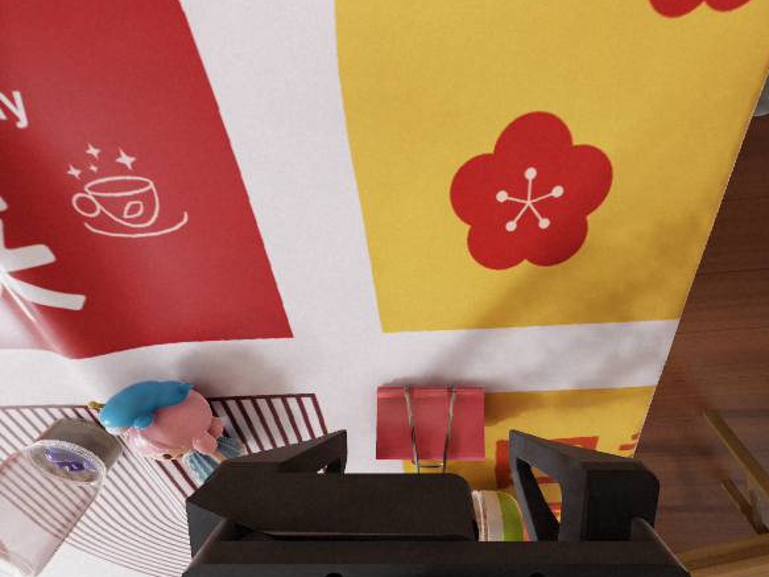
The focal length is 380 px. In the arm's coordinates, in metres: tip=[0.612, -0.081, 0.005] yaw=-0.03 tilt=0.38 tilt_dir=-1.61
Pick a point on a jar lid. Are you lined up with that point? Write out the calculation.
Jar lid: at (79, 432)
Where the gripper would land: (427, 420)
Error right in the image ≈ -0.173 m
Error up in the image ≈ -0.003 m
Image right, in the arm's axes = (cos(yaw), sin(yaw)) = (cos(-0.03), sin(-0.03)) = (1.000, -0.030)
Image up, in the arm's axes = (-sin(yaw), cos(yaw)) = (0.030, 1.000)
Move = error right · image right + error up · image up = -0.173 · (1.000, -0.030) + (-0.003) · (0.030, 1.000) = (-0.173, 0.002) m
Goal = tip + move = (0.612, -0.081) + (-0.173, 0.002) = (0.439, -0.079) m
Distance to move = √((-0.173)² + 0.002²) = 0.173 m
Lined up (within 0.02 m)? 0.173 ≥ 0.02, so no
